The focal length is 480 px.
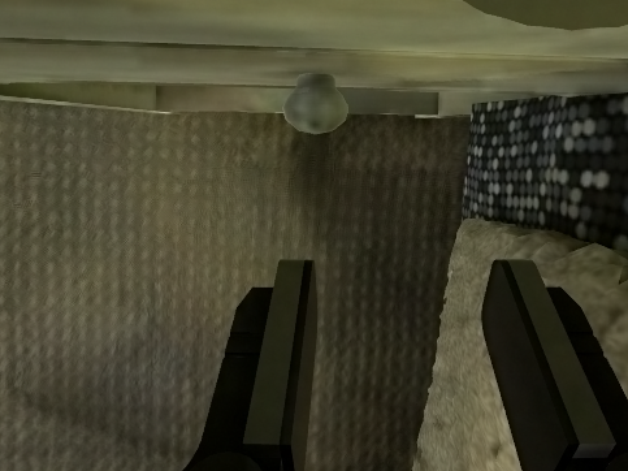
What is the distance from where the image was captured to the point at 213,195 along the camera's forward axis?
620 mm

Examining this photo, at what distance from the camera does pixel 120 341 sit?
0.662m

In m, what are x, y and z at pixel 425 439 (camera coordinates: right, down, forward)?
(0.063, 0.109, 0.275)

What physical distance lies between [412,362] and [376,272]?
138mm

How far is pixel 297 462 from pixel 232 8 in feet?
0.215

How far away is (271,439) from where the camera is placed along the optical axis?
0.233ft

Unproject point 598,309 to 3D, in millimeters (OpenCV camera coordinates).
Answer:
(79, 20, 129)

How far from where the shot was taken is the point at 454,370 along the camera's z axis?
228 millimetres

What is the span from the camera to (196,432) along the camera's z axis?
694mm

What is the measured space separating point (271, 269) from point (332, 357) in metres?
0.147

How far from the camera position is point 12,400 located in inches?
26.62

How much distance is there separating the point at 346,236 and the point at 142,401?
342 mm

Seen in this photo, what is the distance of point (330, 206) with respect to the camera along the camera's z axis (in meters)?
0.626

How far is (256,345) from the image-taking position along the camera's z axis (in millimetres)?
87

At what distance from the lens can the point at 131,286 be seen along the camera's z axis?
646 mm

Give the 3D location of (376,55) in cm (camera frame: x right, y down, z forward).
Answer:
(1.3, -3.6, 8.9)
